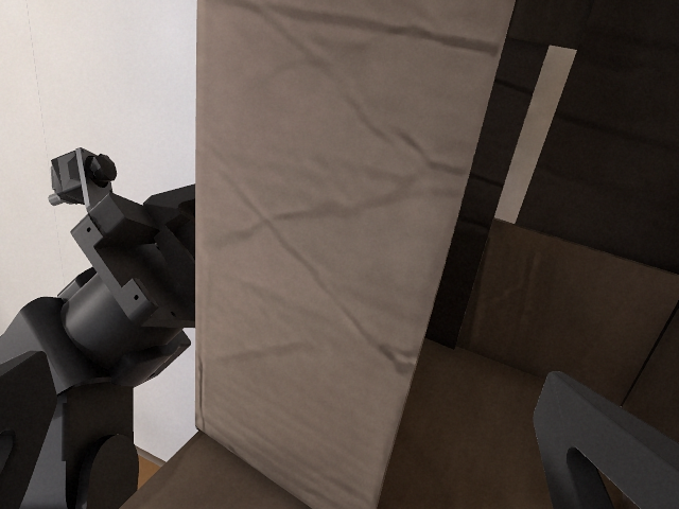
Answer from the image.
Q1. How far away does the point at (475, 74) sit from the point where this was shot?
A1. about 166 mm

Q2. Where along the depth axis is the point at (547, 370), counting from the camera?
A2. about 360 mm

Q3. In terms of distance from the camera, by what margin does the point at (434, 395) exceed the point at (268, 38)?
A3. about 155 mm

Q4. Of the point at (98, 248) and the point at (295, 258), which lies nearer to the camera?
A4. the point at (295, 258)

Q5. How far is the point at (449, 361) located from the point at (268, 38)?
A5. about 258 mm

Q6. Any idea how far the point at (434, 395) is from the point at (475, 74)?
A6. about 225 mm

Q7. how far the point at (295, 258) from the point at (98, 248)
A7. about 116 mm

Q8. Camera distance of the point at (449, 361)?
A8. about 368 mm

